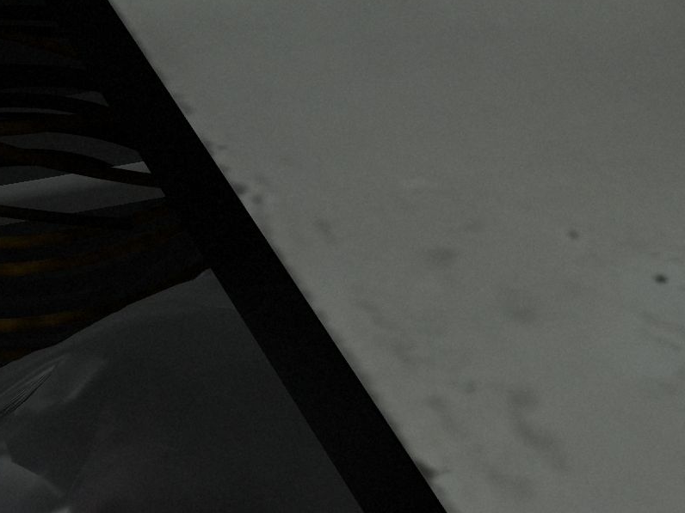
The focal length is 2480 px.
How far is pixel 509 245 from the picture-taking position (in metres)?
0.534

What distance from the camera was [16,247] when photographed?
35.99 inches

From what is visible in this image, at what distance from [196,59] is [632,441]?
6.14 inches

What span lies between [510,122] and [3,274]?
405 millimetres

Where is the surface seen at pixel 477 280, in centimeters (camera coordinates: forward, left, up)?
(52.5, -2.9, -0.5)

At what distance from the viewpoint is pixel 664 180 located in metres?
0.554

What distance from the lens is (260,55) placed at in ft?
1.924

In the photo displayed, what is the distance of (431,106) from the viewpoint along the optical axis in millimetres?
573

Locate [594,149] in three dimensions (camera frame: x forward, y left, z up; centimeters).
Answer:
(56.2, -5.7, 2.4)

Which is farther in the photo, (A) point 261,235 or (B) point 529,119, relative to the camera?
(B) point 529,119

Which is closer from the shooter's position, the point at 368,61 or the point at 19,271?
the point at 368,61

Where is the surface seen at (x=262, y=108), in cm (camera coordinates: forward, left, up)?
(57.0, 1.9, 3.4)

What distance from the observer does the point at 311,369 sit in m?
0.523

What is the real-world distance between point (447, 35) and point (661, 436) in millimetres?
143

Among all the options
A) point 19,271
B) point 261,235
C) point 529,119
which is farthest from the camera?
point 19,271

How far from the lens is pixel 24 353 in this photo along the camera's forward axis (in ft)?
3.215

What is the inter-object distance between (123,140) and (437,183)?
612mm

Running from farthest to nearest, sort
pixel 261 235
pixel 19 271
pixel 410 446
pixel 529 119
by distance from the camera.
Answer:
pixel 19 271 > pixel 529 119 > pixel 261 235 > pixel 410 446

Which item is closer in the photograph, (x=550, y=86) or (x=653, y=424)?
(x=653, y=424)

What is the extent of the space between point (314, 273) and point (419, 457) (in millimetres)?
59

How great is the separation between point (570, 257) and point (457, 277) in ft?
0.085

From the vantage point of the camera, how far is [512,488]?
1.565 ft

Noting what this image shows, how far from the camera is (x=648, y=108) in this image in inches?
22.65
